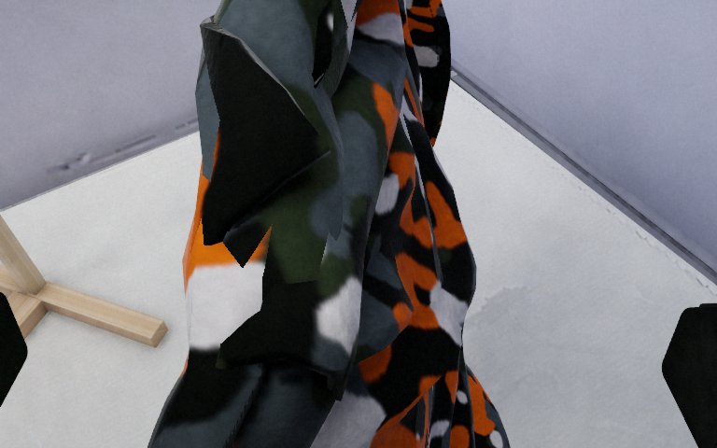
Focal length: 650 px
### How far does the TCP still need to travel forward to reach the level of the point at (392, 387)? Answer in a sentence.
That'd be 0.023 m.

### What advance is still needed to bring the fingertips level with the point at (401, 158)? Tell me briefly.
0.052 m or so.

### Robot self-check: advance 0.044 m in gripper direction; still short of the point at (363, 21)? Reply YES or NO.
YES

